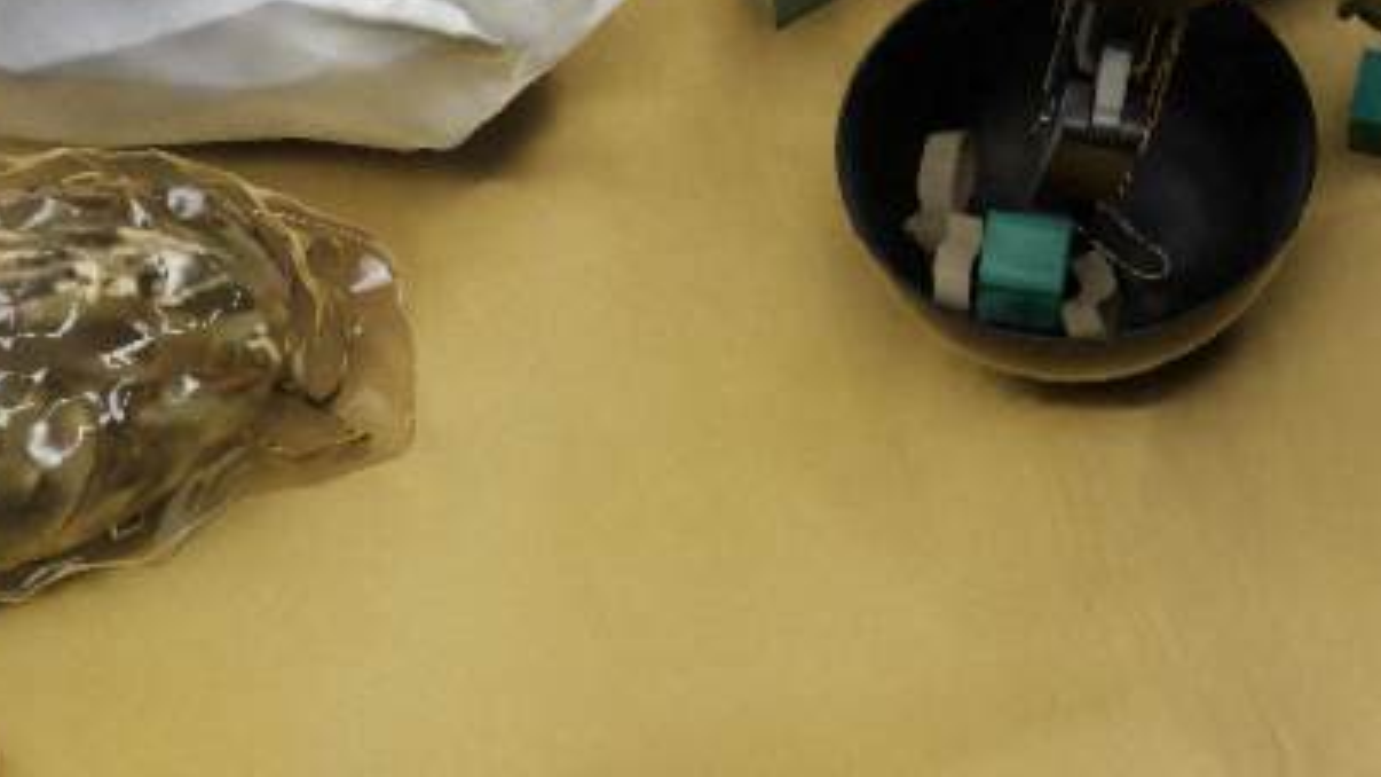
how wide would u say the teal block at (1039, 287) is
Approx. 0.03m.

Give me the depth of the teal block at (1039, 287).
Approx. 1.62m.

